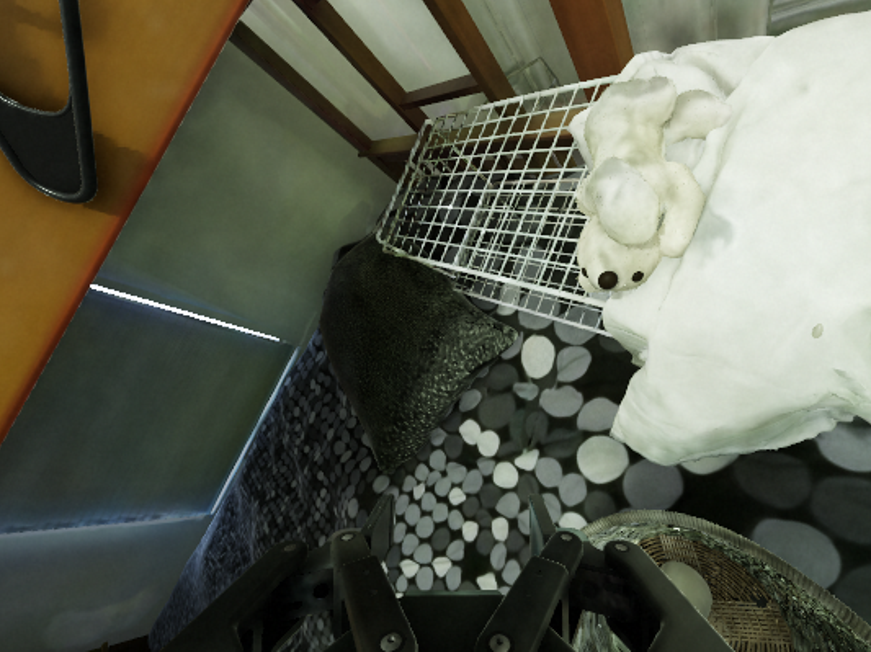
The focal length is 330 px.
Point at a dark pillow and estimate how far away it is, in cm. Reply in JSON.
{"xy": [432, 355], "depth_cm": 74.5}
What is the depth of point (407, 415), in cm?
75.3
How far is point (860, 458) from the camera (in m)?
0.406
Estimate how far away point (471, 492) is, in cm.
71.5
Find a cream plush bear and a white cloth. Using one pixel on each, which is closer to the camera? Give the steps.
Cream plush bear: at (636, 105), depth ≈ 26.8 cm
White cloth: at (824, 126), depth ≈ 22.2 cm
Comparison: 22.2 < 26.8
Closer: white cloth
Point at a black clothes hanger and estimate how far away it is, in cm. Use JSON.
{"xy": [41, 159], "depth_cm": 17.4}
